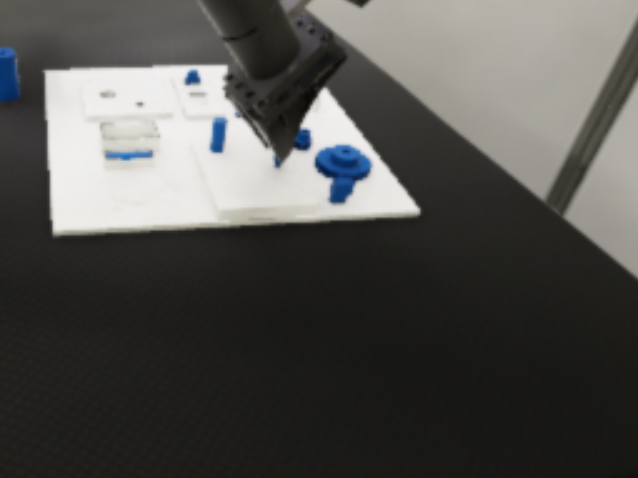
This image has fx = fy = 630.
Looking at point (253,296) and point (203,173), the one further back is point (203,173).
The actual distance between point (203,173) and point (141,116) is close to 158 mm.
The segment joining point (253,296) and point (178,28) has a length of 658 mm.
Measured from the camera, point (491,384) is 551 mm away.
In this image, the depth of point (261,259) is roughly 620 mm.
